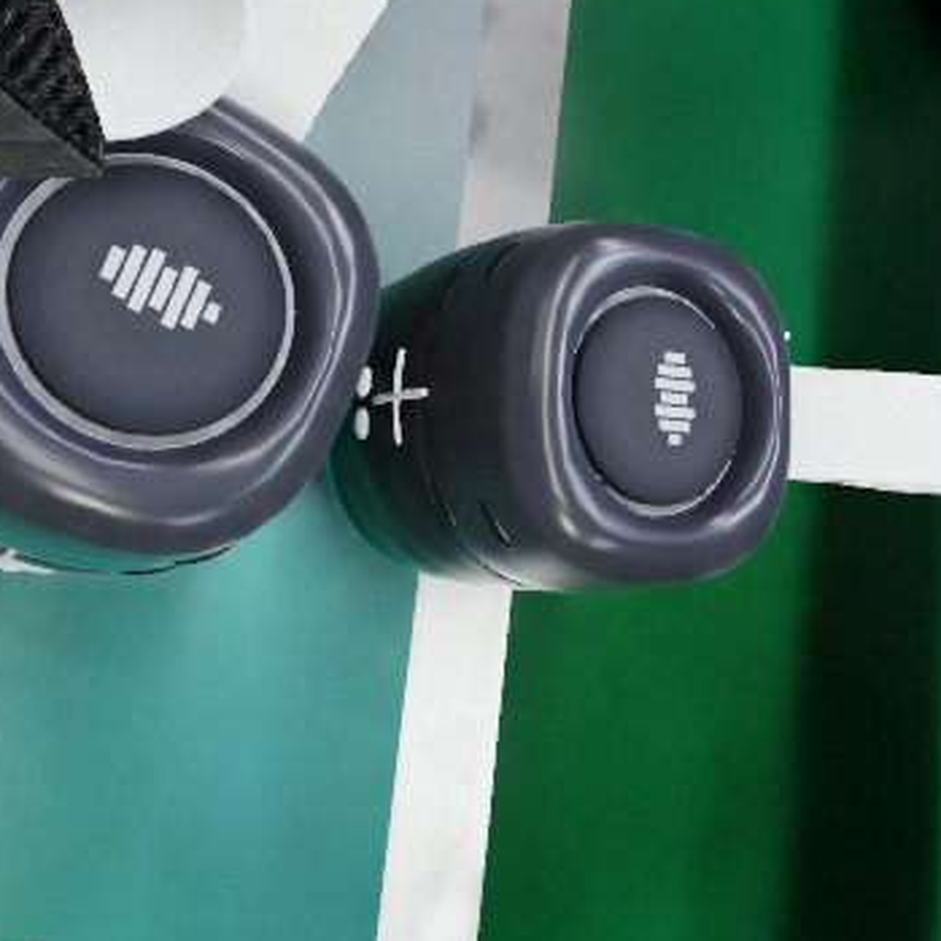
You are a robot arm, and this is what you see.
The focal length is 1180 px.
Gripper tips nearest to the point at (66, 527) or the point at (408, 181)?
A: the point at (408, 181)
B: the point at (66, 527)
B
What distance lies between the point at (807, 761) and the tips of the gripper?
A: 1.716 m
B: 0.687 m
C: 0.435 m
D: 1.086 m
C
